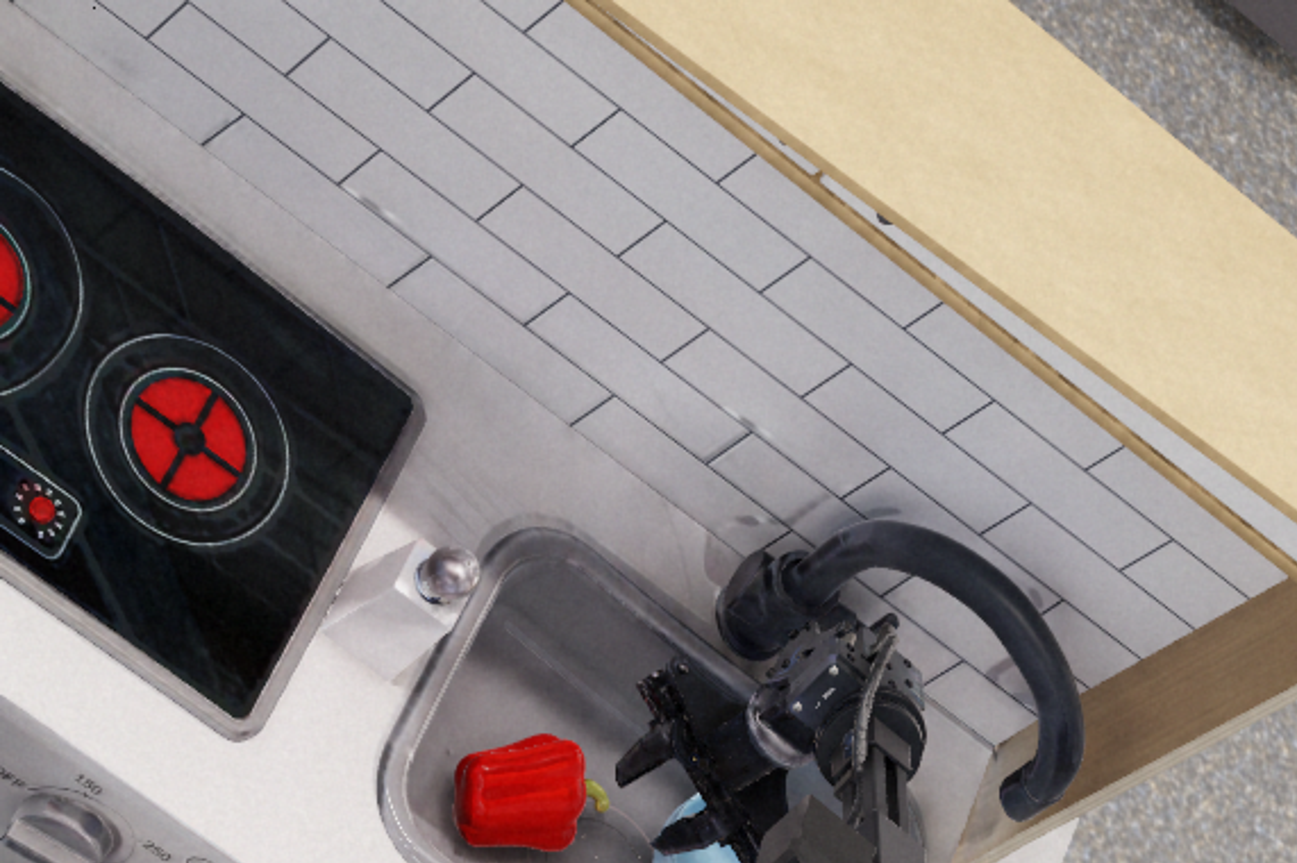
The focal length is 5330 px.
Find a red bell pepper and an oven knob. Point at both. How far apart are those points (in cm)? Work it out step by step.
Red bell pepper: at (507, 802), depth ≈ 241.0 cm
Oven knob: at (76, 827), depth ≈ 228.5 cm
Offset across the image ≈ 17.0 cm
Depth offset = 241.0 − 228.5 = 12.5 cm
Distance = √(offset across the image² + depth offset²) = √(17.0² + 12.5²) = 21.1 cm
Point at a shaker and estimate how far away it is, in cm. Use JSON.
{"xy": [403, 591], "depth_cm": 230.9}
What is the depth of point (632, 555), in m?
2.47
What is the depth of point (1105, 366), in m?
2.14
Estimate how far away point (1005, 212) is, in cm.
213.1
